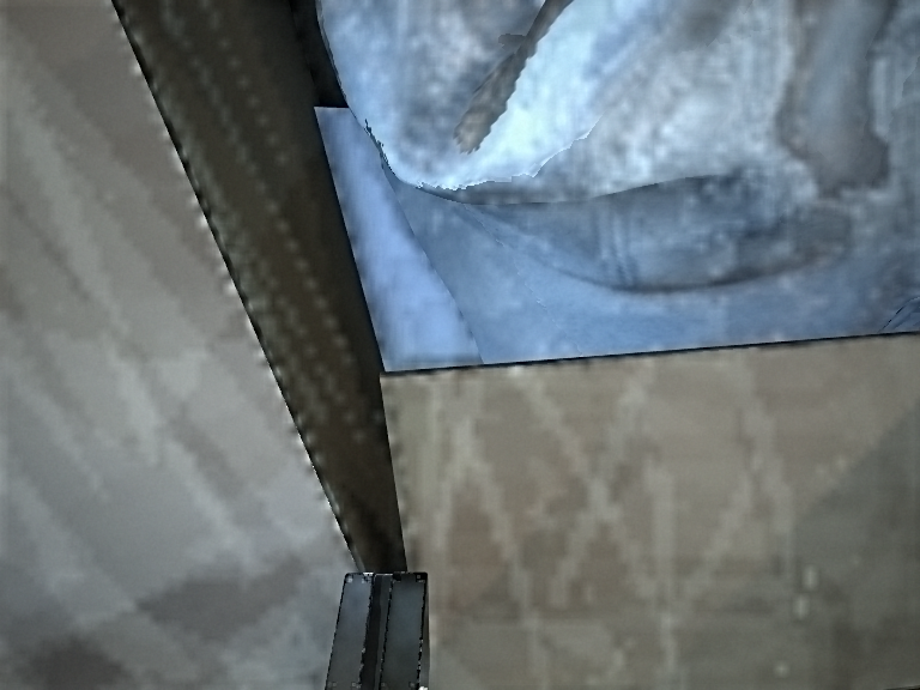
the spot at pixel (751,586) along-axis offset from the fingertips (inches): 1
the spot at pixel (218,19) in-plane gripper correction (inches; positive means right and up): [-1, +3]
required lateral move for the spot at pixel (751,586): right
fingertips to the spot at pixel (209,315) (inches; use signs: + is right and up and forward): [-1, +2, +1]
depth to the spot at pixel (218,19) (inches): 6
